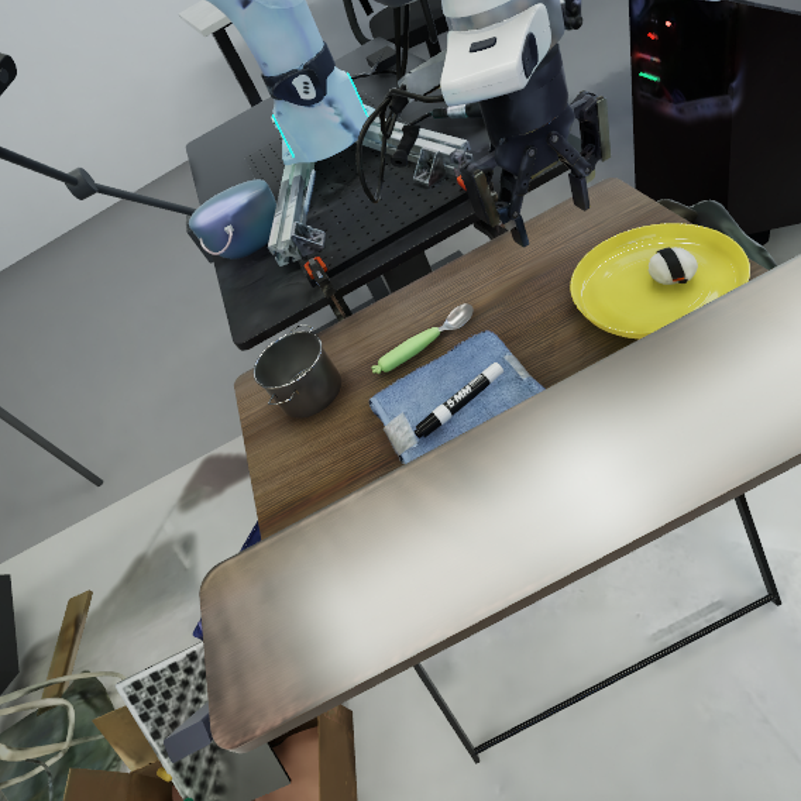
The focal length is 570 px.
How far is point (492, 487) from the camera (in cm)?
42.1
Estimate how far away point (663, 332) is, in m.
0.453
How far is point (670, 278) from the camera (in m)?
0.627
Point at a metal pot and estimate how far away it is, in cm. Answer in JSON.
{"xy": [316, 385], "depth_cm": 70.2}
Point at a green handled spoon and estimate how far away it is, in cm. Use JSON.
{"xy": [413, 343], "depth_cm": 71.9}
